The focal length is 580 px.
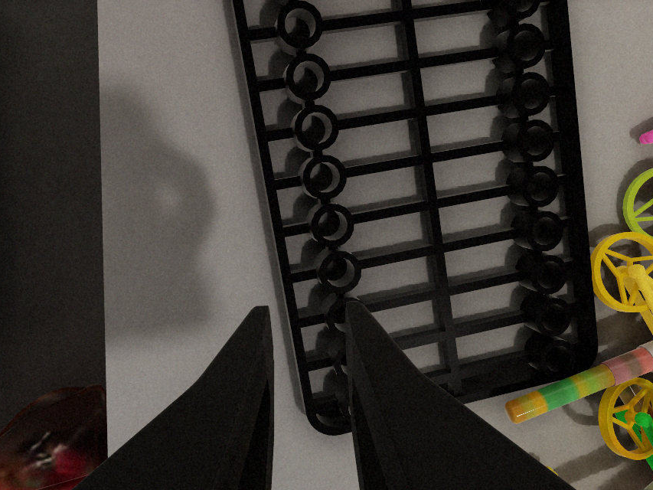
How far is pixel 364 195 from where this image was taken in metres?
0.188

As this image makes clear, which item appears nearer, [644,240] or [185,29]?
[185,29]

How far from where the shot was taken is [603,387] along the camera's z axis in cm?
19.3

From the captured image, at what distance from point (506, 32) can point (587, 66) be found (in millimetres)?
36

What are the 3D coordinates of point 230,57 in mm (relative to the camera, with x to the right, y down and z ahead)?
(-29, -57, 174)

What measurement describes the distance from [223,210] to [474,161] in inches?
3.35

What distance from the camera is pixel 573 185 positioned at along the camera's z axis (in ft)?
0.640

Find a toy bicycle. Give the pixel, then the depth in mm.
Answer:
(618, 372), 193 mm

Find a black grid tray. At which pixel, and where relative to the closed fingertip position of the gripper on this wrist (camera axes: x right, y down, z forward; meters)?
[554,368], offset (0.083, 0.026, 0.083)

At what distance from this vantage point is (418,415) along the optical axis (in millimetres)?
69

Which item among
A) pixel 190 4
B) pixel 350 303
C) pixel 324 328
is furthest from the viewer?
pixel 324 328

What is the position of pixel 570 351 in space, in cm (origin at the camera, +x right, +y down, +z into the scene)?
(8.4, 3.7, 19.8)

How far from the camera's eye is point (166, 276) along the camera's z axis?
0.587 ft

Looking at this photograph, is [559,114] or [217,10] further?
[559,114]

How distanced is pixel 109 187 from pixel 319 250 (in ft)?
0.222

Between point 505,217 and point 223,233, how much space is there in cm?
9.6

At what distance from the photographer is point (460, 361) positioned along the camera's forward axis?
0.664ft

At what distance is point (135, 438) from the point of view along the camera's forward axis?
0.066 m

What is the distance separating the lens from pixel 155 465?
6.1 cm
